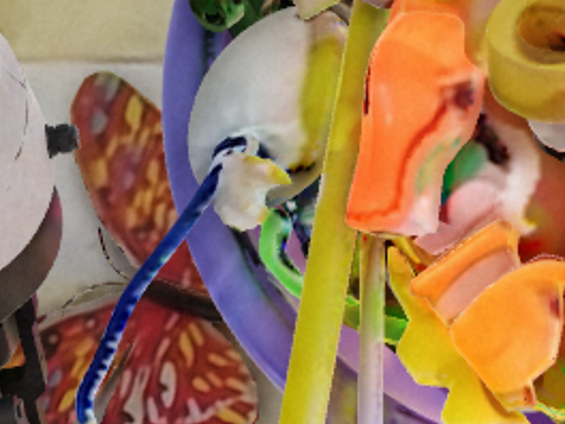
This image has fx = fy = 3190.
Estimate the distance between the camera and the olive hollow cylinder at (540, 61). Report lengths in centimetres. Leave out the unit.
105.5
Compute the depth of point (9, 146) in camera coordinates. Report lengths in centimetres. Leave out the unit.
99.9
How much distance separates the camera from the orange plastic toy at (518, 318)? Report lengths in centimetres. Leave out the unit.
105.6
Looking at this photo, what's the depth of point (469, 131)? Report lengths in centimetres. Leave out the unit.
108.8
